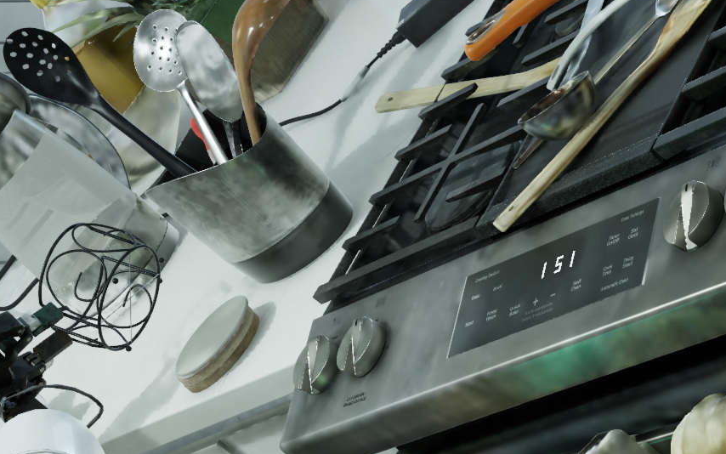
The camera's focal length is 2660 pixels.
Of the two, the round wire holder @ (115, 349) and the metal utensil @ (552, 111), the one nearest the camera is the metal utensil.
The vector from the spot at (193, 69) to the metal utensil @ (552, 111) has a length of 0.6 metres.
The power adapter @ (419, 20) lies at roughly 2.9 metres from the camera.
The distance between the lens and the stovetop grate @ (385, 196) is 2.5 metres.
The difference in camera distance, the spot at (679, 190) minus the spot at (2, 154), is -0.9 metres.
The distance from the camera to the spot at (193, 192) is 2.6 metres.
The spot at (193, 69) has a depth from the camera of 2.7 metres.
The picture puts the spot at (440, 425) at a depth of 2.3 metres.
